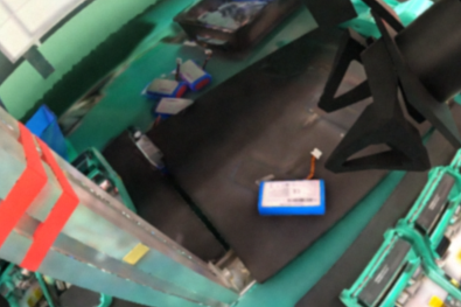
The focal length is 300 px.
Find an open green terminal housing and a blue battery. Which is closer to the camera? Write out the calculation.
Open green terminal housing: at (32, 297), depth ≈ 35.3 cm
Blue battery: at (301, 199), depth ≈ 29.2 cm
Compare the depths: 29.2 < 35.3
Closer to the camera: blue battery
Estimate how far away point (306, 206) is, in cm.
28.8
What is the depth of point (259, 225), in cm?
31.2
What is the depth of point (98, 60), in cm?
63.5
